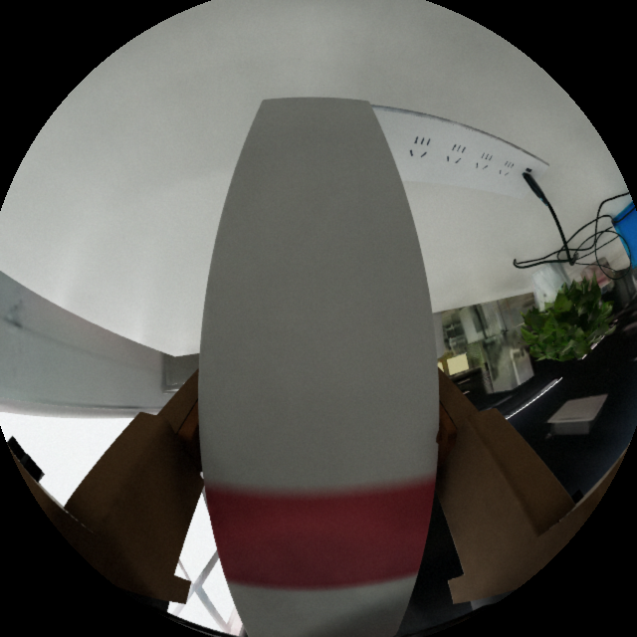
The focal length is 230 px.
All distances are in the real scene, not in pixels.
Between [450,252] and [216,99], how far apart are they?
37.7 cm

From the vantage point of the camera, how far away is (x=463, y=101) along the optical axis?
95mm

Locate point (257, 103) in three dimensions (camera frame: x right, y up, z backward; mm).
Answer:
(-39, 136, -97)

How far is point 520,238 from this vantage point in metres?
0.306

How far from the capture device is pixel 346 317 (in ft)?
0.130

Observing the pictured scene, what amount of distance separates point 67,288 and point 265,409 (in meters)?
0.380

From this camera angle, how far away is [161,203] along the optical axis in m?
0.150

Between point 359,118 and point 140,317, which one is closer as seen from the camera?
point 359,118

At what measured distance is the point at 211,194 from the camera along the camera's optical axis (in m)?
0.161

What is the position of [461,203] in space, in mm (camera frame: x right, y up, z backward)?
(173, 139, -219)

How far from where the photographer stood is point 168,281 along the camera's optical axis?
0.260m

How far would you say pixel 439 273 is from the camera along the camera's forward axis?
1.343 ft

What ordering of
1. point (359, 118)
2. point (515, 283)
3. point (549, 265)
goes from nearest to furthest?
point (359, 118)
point (549, 265)
point (515, 283)

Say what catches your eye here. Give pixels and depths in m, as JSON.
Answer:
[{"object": "green plant", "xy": [573, 343], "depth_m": 0.328}, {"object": "black cable", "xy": [532, 186], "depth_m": 0.152}]

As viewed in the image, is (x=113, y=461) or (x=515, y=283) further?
(x=515, y=283)

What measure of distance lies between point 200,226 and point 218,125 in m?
0.106

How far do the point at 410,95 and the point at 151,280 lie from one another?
0.336 metres

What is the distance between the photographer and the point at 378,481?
32 millimetres
